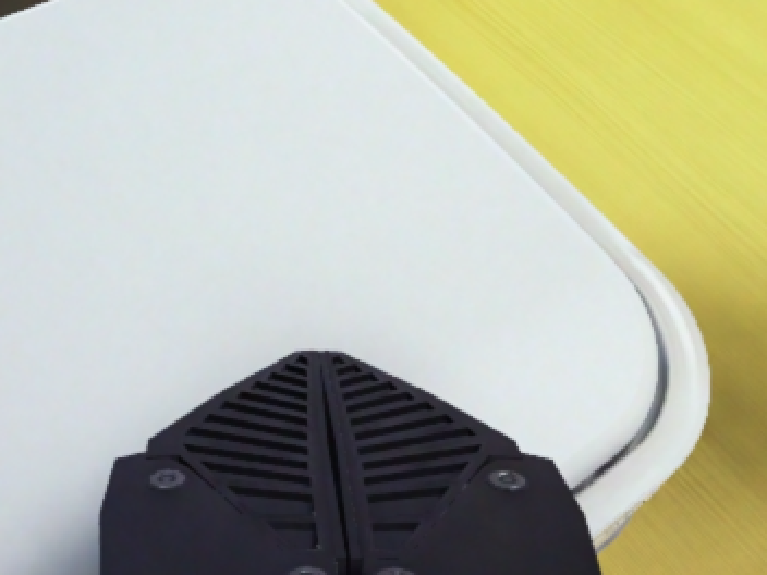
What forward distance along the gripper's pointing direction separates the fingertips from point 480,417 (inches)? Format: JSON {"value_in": 0.9}
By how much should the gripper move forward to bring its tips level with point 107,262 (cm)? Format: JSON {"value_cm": 5.0}
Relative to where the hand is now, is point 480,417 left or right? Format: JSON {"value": "right"}
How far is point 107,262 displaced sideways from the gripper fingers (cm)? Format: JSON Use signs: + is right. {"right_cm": -4.8}
